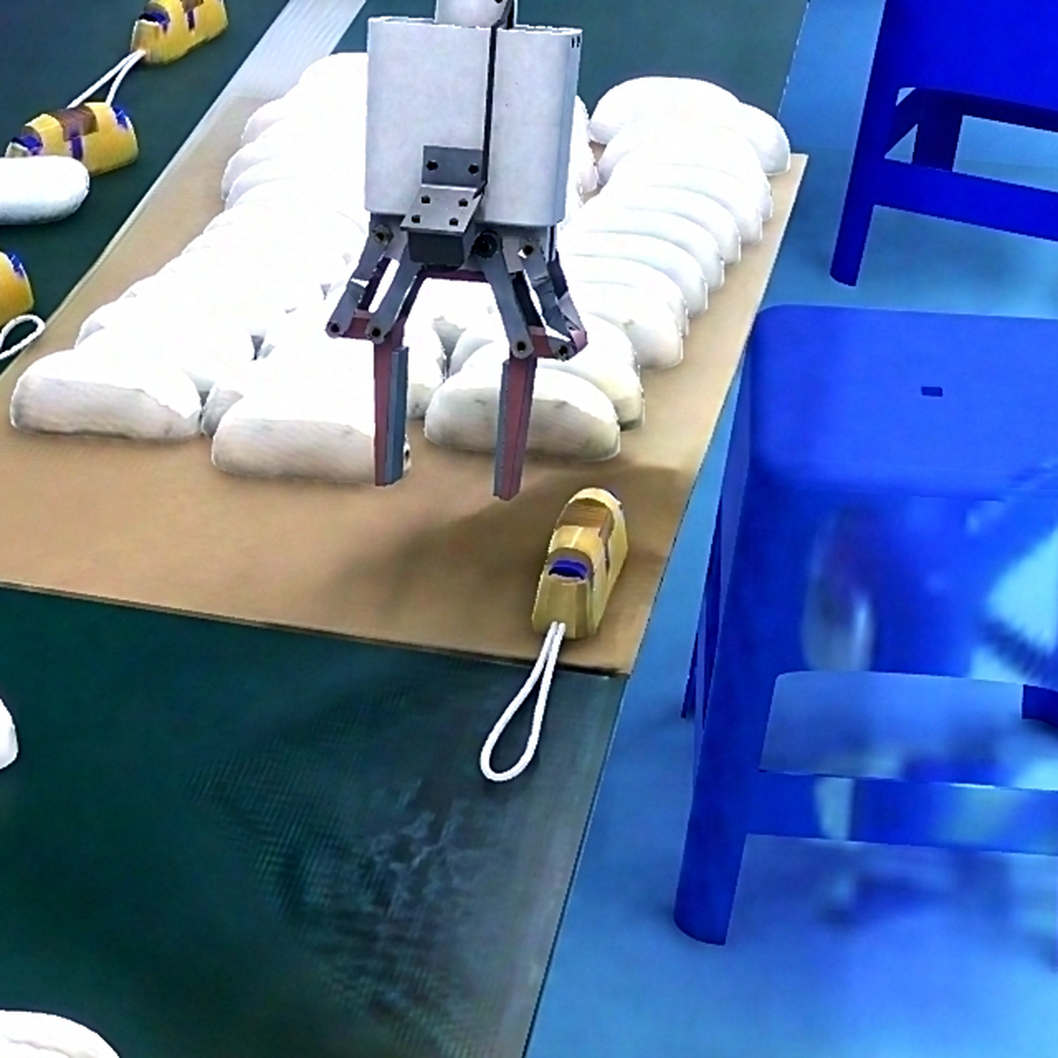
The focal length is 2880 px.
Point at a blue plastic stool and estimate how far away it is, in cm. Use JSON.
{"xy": [916, 505], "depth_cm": 211.4}
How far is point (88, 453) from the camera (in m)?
1.435
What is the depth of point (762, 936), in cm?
230.1
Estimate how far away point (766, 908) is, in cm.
233.3
